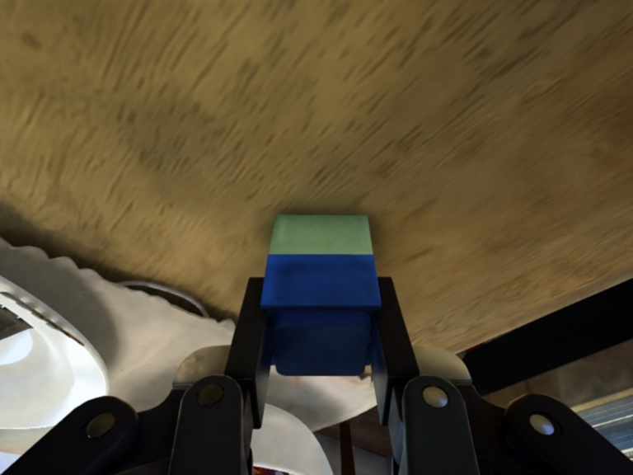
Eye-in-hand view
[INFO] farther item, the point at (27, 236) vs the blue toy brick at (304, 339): The point at (27, 236)
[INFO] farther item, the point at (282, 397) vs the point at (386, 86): The point at (282, 397)
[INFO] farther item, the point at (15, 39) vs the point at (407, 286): The point at (407, 286)
